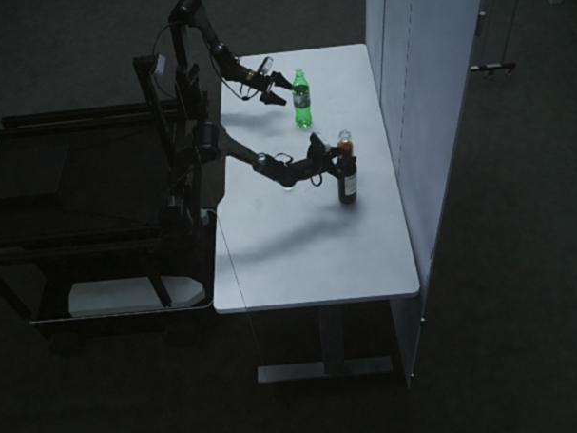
- depth from camera for the green soda bottle at (x=299, y=83)
Use feet. Roughly is fine. Answer in a sentence.
- Along the camera's viewing axis, the green soda bottle at (x=299, y=83) is 6 feet out.
- What is the distance between the camera and the wine bottle at (x=350, y=197) in feet? Roughly is fine. Answer in a sentence.
- The camera sees the wine bottle at (x=350, y=197) at a depth of 6 feet.
- Based on this photo, what's the distance between the point at (x=188, y=178) and the point at (x=571, y=351) in feet? Roughly is fine. Answer in a sentence.
- The point at (x=571, y=351) lies at a distance from the point at (x=188, y=178) of about 6 feet.
- Would the point at (x=571, y=351) be farther from the viewpoint than the point at (x=312, y=220)?
- yep
